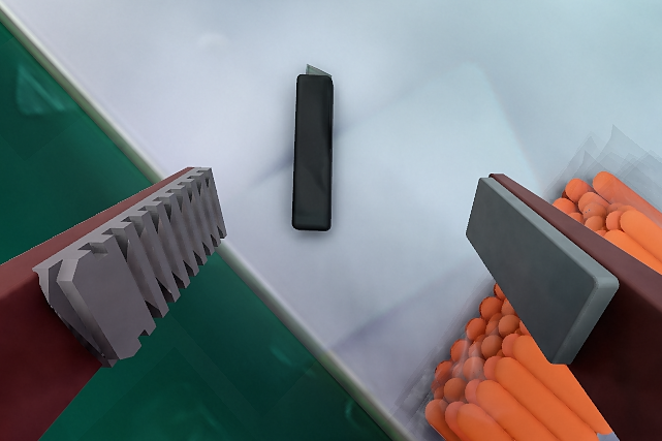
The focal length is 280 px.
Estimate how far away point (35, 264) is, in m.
0.036
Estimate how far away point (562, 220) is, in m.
0.050
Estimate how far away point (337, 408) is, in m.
0.160
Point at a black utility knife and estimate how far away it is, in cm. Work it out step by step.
Position in the image: (314, 191)
Edge pixels: (294, 147), (332, 148)
Size in the image = √((332 - 294)² + (148 - 147)²) = 38 px
Actual size ≈ 2.3 cm
Distance = focal length × actual size / size in the image = 280 × 2.3 / 38 = 16.9 cm
